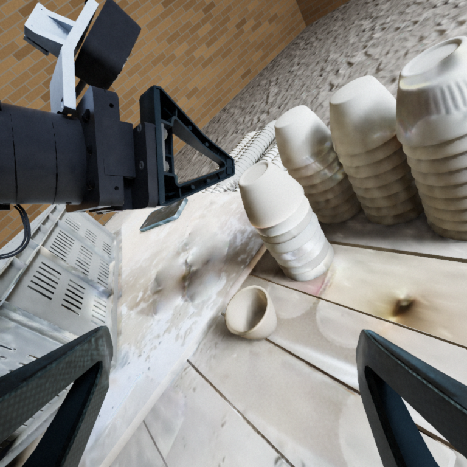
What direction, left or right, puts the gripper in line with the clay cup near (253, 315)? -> right
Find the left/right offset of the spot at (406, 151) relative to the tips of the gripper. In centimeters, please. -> right by 14.7 centimeters
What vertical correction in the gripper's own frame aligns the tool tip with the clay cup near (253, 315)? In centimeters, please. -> down by 14.1 centimeters
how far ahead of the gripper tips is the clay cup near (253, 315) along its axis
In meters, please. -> 0.188 meters
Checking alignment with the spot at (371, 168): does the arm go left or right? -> right
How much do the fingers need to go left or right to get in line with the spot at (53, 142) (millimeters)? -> left by 100 millimeters
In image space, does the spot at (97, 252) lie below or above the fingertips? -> above
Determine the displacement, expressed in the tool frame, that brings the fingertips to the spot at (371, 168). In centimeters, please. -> right by 13.7 centimeters, then up by 3.7 centimeters, then forward by 19.4 centimeters
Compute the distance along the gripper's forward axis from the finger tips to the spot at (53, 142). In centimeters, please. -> 7.6 centimeters
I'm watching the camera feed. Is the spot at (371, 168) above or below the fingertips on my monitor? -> above
